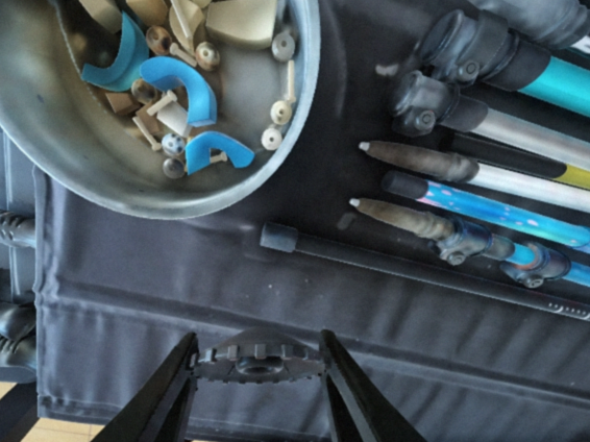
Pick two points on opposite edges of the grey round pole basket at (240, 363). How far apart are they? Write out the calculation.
Real size ≈ 4.4 cm
Edge pixels: (193, 355), (326, 355)
Size in pixels = 326 - 193 = 133 px
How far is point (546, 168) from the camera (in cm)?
14.3
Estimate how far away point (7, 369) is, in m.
0.264
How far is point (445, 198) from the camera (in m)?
0.138
